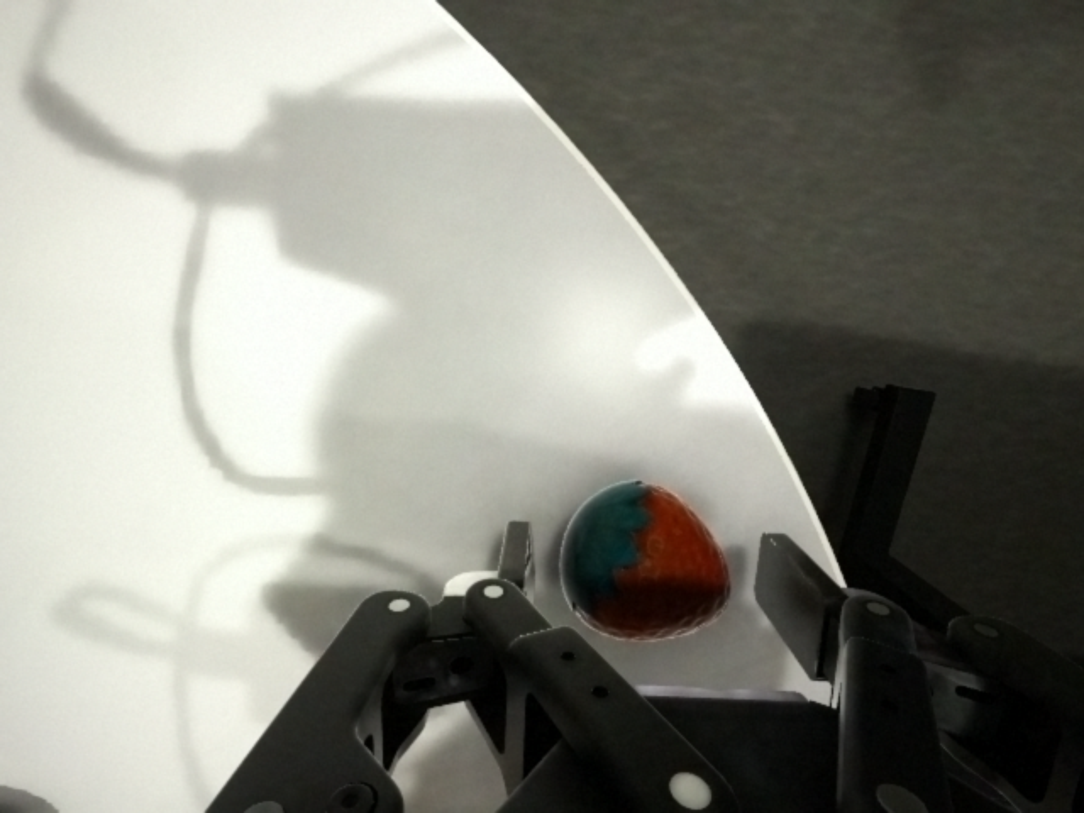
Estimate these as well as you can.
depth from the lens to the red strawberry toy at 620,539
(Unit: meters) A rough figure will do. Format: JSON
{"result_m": 0.14}
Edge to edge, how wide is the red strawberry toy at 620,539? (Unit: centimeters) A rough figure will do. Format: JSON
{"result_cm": 4}
